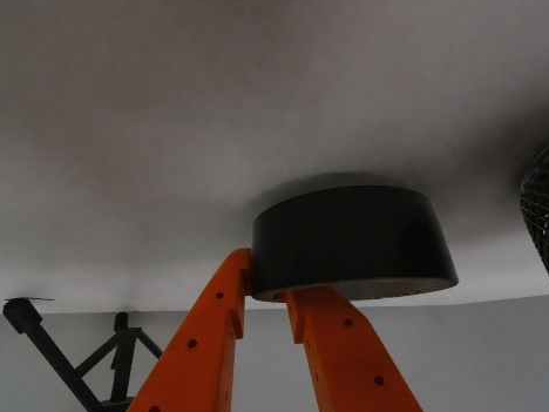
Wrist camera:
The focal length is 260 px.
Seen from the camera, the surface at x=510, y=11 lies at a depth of 0.027 meters.
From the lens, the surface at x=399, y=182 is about 0.061 meters away.
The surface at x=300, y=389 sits 0.388 meters from the camera.
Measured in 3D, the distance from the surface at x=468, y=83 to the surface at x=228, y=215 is 0.059 meters.
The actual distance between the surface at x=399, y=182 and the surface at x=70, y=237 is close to 0.100 meters.
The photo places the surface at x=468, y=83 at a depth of 0.036 meters.
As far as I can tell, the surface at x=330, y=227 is 0.048 meters from the camera.
